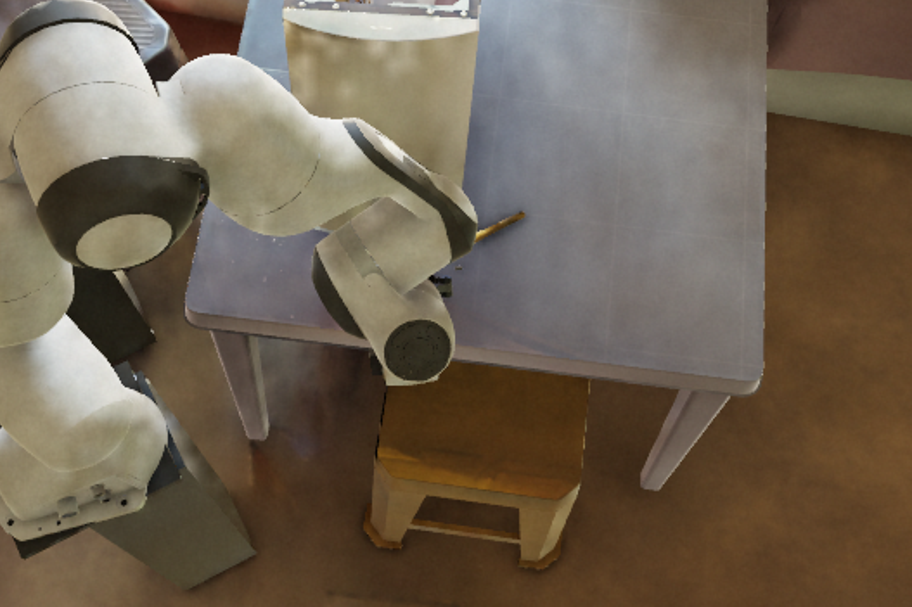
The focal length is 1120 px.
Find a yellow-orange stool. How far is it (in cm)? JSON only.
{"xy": [540, 459], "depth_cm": 163.9}
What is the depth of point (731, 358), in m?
1.454
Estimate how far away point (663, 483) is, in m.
2.053
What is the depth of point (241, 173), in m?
0.863
